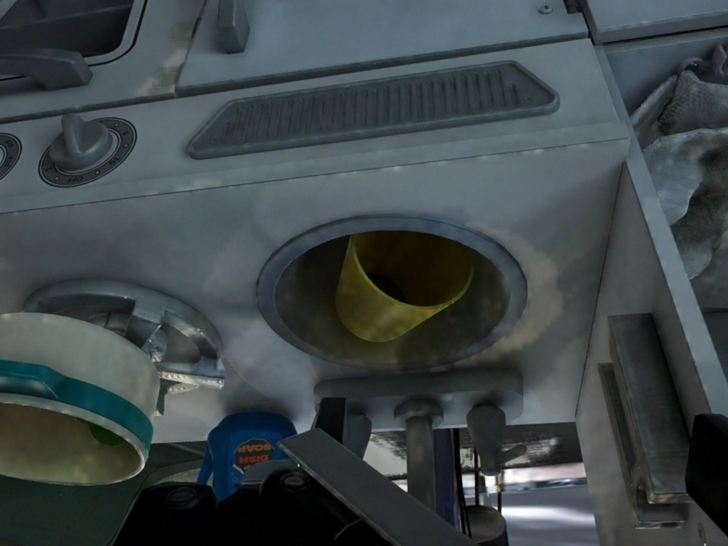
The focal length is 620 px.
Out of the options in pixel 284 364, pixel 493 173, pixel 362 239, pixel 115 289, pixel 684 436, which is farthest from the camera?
pixel 284 364

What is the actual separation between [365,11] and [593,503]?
14.92 inches

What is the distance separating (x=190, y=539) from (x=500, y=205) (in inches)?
9.81

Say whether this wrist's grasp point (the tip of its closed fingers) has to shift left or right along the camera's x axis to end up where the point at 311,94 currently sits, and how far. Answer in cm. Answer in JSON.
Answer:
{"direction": "left", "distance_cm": 6.8}

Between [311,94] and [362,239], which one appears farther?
[362,239]

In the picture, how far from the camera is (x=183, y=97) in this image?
14.97 inches

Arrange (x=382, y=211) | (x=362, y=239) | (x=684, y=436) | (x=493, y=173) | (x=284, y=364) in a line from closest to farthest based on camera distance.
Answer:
(x=684, y=436)
(x=493, y=173)
(x=382, y=211)
(x=362, y=239)
(x=284, y=364)

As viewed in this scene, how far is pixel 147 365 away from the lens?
37.7 centimetres

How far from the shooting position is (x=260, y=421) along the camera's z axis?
49.6 centimetres

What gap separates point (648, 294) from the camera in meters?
0.269

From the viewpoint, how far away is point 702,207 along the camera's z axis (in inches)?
15.26

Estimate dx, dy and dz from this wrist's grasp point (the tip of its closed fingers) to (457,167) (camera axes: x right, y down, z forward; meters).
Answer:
(0.005, -0.090, 0.127)

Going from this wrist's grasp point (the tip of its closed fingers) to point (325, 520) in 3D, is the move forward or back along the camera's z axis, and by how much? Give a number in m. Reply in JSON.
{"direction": "back", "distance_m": 0.070}

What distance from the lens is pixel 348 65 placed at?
0.359 m

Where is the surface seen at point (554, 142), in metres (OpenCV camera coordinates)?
(0.088, -0.060, 0.285)

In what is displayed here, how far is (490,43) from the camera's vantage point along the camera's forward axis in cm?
34.6

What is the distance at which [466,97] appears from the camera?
12.62 inches

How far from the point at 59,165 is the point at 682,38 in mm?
349

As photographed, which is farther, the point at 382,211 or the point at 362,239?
the point at 362,239

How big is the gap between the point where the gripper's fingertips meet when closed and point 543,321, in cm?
24.0

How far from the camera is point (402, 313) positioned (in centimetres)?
35.7

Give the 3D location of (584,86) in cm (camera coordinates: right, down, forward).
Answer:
(11.1, -9.4, 31.2)

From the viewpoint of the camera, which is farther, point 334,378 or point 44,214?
point 334,378

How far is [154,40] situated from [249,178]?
0.176 m

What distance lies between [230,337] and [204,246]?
9.5cm

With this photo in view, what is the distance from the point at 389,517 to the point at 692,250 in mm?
373

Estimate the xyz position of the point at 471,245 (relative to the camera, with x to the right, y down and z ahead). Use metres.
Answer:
(0.058, -0.015, 0.336)
